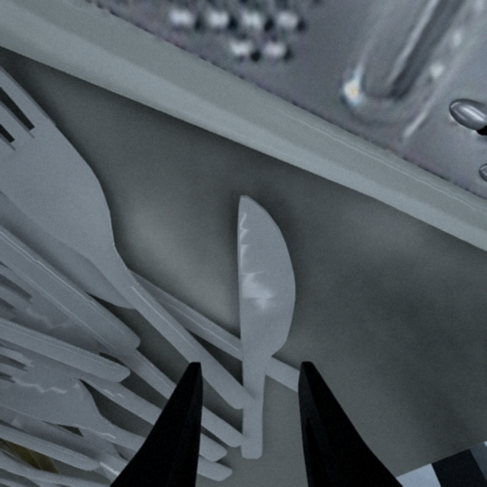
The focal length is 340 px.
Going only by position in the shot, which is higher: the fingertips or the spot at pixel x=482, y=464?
the fingertips

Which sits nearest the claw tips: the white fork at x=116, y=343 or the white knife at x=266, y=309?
white knife

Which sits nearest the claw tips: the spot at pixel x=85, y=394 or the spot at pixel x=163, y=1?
spot at pixel x=85, y=394

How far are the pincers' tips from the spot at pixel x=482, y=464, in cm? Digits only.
40.4

